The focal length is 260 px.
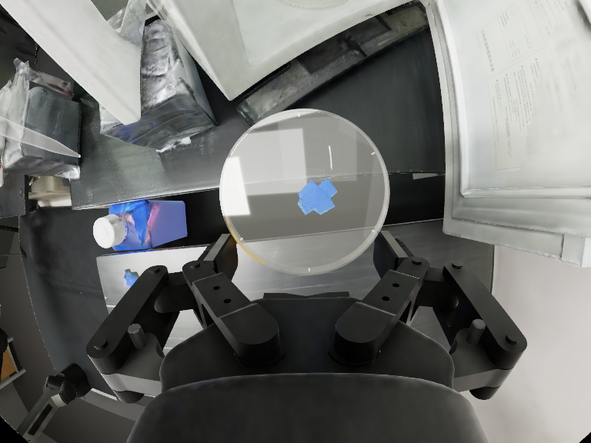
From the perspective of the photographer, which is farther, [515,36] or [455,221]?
[455,221]

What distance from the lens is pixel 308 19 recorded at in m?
0.205

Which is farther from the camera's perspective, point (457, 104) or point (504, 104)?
point (457, 104)

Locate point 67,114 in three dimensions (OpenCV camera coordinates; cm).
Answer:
(-33.5, -15.8, 24.6)

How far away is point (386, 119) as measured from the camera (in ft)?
0.939

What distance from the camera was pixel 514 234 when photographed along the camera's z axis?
0.151 m

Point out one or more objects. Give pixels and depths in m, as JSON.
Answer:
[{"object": "white capped bottle", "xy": [164, 224], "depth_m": 0.356}]

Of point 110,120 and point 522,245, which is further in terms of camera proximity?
point 110,120

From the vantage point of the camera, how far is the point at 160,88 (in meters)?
0.177

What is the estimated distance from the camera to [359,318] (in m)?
0.063

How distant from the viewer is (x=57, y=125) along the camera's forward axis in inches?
9.00

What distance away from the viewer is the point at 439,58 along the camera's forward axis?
239mm

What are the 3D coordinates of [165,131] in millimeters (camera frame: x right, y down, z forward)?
(-141, -98, 241)

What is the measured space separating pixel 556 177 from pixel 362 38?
0.278 metres

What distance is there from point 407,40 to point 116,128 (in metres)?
0.375

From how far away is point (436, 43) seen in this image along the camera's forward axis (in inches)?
9.32

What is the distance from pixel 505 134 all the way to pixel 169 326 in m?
0.268

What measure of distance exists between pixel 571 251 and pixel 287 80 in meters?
0.308
